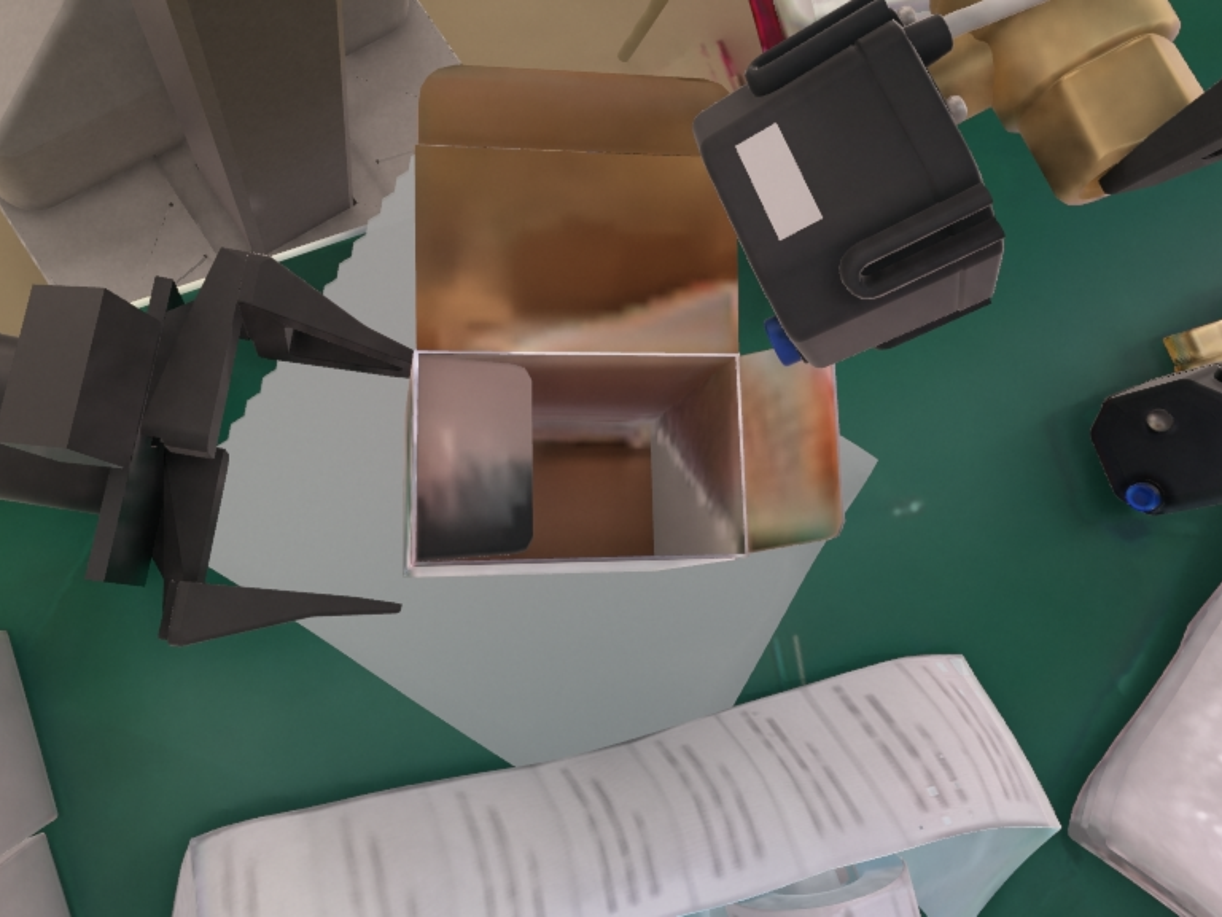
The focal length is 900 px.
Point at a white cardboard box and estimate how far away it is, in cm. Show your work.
Location: (643, 411)
Endpoints: (623, 73), (623, 571)
Span in the image = 571 - 73 = 498 px
Actual span ≈ 20.0 cm
Depth = focal length * actual span / span in the image = 900 * 20.0 / 498 = 36.1 cm
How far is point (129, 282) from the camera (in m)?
0.918
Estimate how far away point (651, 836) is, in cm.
32.8
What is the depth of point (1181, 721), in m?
0.397
